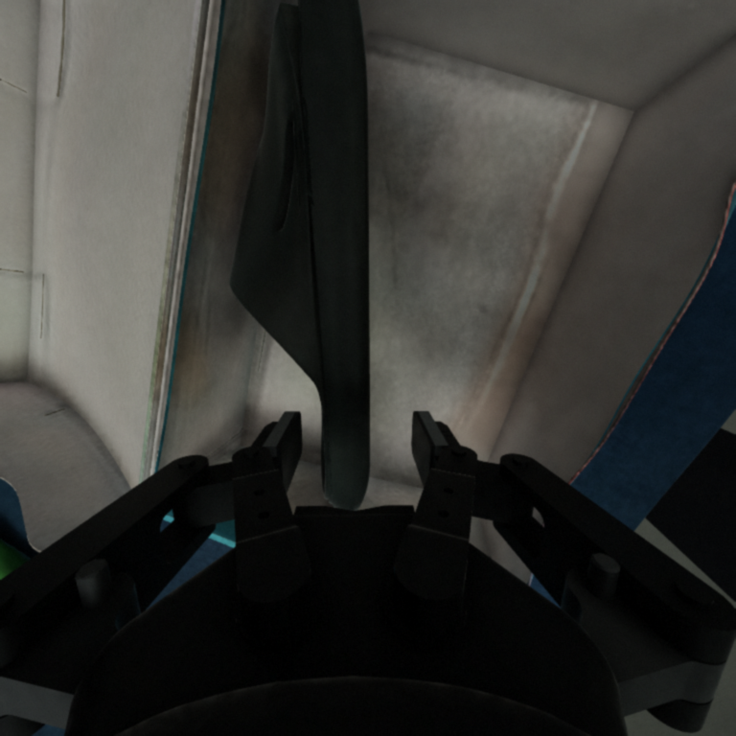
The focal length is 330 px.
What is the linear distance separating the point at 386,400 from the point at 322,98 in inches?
7.08

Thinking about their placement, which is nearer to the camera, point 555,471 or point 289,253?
point 289,253

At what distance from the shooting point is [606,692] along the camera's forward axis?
4.7 centimetres

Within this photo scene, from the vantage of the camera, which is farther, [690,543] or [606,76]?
[690,543]

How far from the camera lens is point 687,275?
12.7cm

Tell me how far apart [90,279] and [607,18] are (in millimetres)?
279

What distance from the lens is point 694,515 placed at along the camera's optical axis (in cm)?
37.0

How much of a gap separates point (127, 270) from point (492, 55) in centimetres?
22.5

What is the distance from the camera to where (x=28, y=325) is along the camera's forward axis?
0.251 m

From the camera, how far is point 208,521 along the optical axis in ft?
0.337

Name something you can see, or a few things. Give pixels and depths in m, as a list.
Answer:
- black slipper (305, 129): 0.112 m

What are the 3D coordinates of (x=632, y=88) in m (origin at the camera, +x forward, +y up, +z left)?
(0.170, 0.146, -0.138)

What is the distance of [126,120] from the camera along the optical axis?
0.158m

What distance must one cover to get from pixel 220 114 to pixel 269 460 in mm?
144

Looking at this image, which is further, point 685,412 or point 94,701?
point 685,412

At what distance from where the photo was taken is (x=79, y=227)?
0.187 meters

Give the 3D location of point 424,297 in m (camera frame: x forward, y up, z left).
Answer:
(0.225, 0.049, -0.039)

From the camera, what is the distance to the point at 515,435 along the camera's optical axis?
0.703 ft
